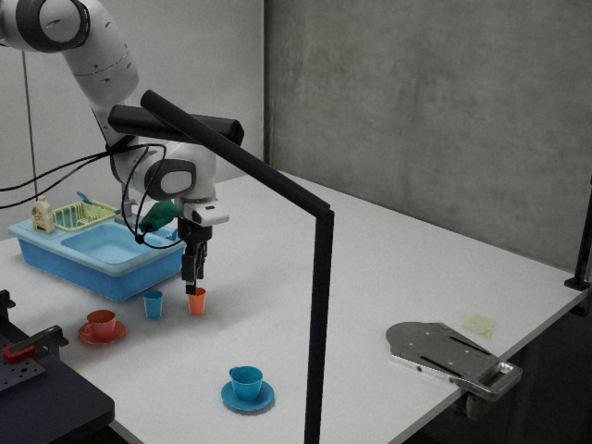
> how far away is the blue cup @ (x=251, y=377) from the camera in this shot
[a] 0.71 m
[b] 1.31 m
b
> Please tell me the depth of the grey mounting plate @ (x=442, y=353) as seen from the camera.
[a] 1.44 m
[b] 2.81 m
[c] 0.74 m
a
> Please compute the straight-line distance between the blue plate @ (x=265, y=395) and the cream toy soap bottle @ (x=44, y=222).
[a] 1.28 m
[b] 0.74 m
b
